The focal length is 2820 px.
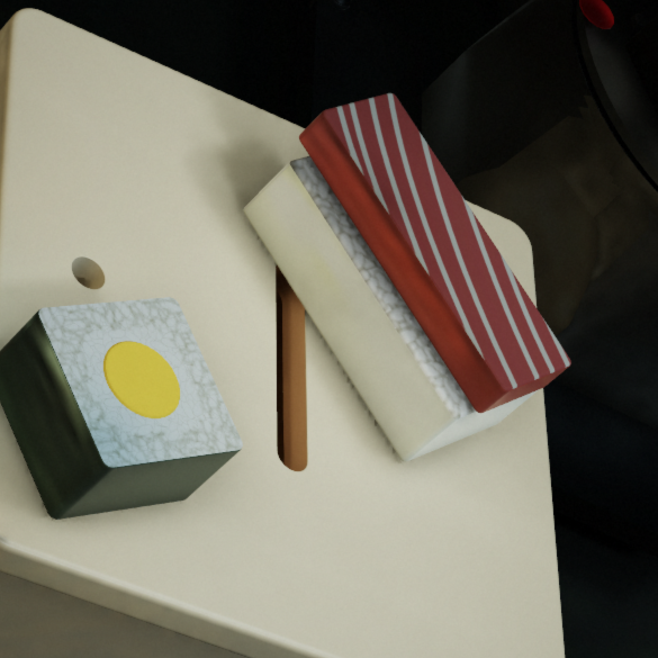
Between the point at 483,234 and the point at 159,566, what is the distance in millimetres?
120

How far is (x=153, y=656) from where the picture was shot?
1.991 feet

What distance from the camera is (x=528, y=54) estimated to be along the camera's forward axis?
0.805 meters

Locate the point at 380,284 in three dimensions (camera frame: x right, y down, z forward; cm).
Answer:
(1.2, -1.0, 63.7)

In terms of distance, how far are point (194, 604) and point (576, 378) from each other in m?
0.259

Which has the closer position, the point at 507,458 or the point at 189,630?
the point at 189,630

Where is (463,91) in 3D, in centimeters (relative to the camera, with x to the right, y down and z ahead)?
(4.0, -7.0, 83.0)

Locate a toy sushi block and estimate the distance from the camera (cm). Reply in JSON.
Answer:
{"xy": [155, 402], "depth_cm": 57.3}

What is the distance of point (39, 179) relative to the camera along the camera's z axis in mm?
622

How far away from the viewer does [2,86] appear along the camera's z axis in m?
0.636

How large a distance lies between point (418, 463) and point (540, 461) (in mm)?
39

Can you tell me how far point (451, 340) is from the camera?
629mm

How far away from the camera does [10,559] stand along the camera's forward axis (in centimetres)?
56.4

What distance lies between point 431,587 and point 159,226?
0.102 meters

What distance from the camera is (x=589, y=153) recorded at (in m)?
0.780

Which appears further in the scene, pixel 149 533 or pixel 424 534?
pixel 424 534

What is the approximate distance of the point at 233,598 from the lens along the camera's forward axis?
588mm

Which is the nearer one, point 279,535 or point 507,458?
point 279,535
